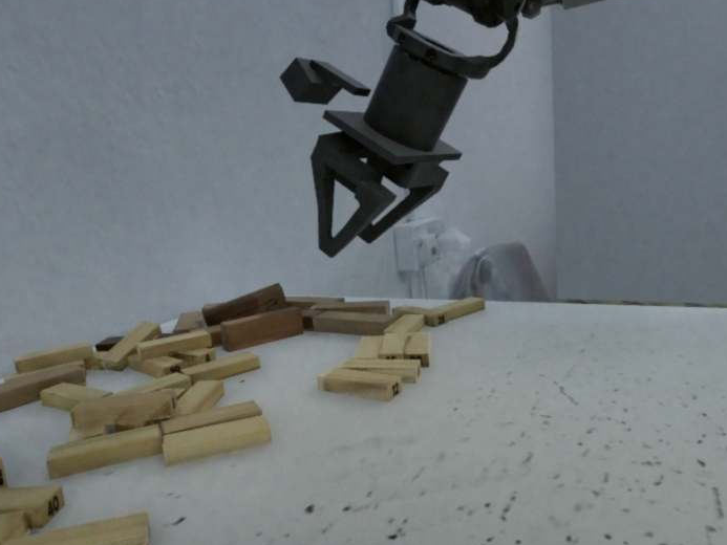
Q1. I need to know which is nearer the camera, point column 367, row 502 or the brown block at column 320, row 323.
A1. point column 367, row 502

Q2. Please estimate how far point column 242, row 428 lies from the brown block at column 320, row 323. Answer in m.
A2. 0.201

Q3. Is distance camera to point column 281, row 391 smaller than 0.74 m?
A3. Yes

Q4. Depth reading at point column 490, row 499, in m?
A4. 0.224

